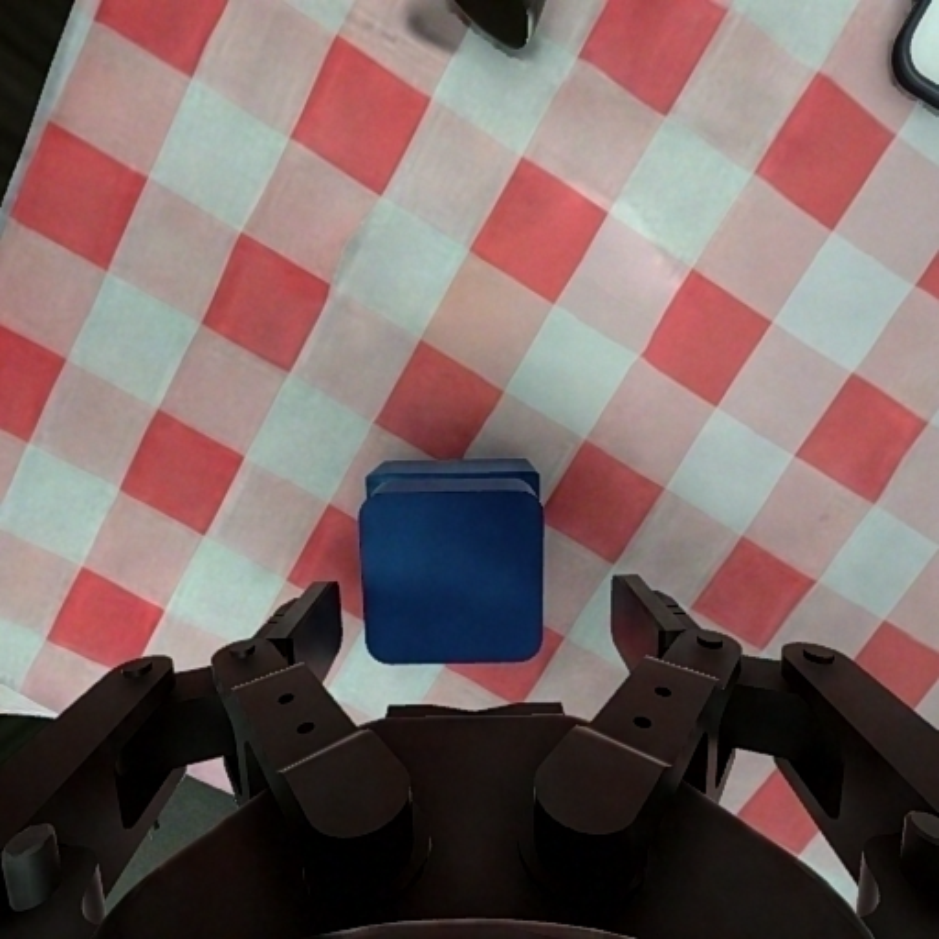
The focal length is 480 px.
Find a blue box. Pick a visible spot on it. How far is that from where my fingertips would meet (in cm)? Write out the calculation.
Where the fingertips would meet: pixel (475, 600), depth: about 15.2 cm
Blue box: pixel (475, 574), depth: about 15.7 cm
Ahead = object depth - fingertip depth = 15.7 - 15.2 = 0.5 cm
Right of the fingertips: about 0.0 cm
Down from the fingertips: about -0.7 cm
Total distance = sqrt(ahead^2 + right^2 + down^2) = sqrt(0.5^2 + 0.0^2 + (-0.7)^2) = 0.9 cm
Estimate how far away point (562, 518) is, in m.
0.212
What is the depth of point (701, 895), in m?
0.051
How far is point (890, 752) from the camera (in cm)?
6.9
